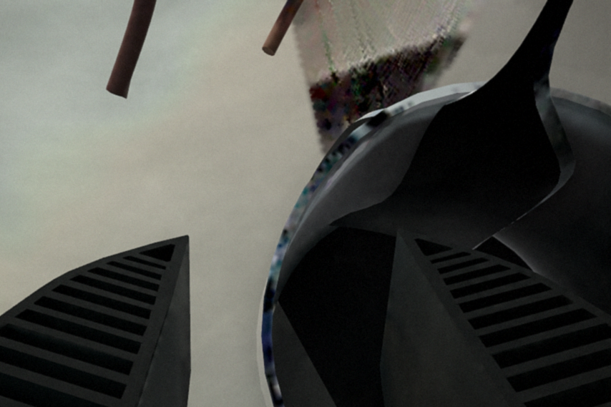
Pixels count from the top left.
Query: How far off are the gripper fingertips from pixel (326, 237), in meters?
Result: Estimated at 0.100 m.
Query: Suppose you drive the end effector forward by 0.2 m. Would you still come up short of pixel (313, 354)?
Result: No
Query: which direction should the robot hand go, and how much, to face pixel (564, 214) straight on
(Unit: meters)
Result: The move is 0.050 m right and 0.006 m up.
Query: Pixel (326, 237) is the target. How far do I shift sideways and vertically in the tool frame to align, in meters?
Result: To center pixel (326, 237) on the tool axis, the gripper moves 0.017 m right and 0.031 m down.
